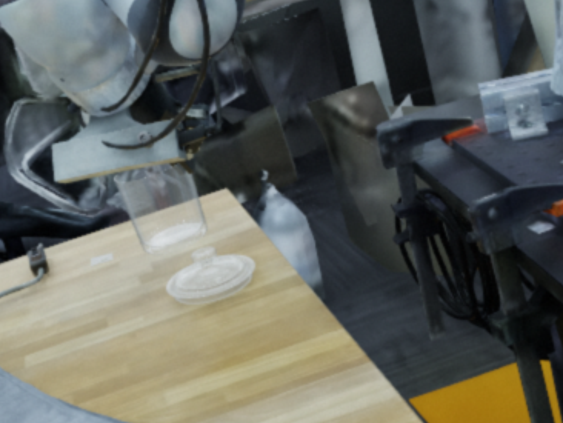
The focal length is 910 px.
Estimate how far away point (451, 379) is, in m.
1.98
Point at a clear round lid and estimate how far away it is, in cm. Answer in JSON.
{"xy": [214, 286], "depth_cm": 89.1}
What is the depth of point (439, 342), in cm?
213.1
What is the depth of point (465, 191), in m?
0.87
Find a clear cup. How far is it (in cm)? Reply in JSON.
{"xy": [149, 199], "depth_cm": 102.0}
